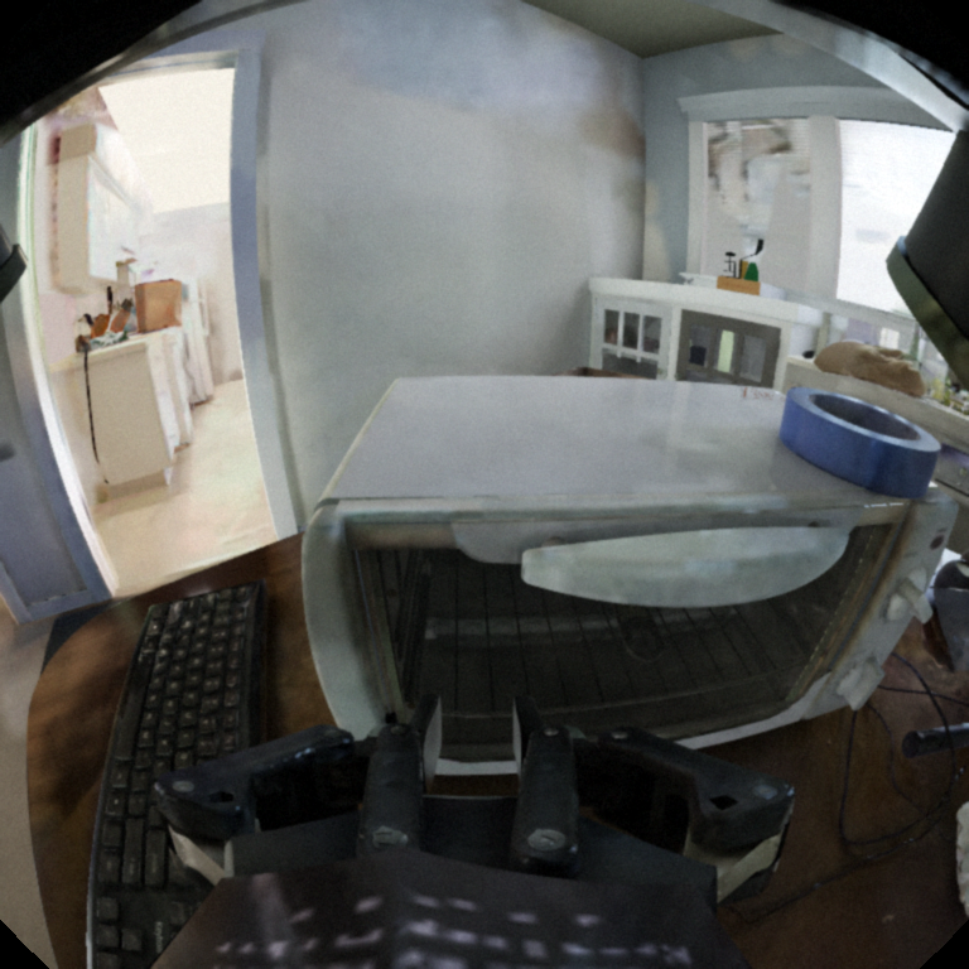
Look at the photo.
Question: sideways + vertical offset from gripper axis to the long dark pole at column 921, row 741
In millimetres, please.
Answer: right 296, down 82

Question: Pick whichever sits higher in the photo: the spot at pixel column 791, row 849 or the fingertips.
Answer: the fingertips

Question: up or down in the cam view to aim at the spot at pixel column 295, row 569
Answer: up

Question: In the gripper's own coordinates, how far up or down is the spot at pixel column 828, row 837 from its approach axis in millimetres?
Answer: down 139

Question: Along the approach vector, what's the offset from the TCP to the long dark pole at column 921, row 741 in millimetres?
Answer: 19

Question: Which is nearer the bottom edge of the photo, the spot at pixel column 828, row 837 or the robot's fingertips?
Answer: the spot at pixel column 828, row 837

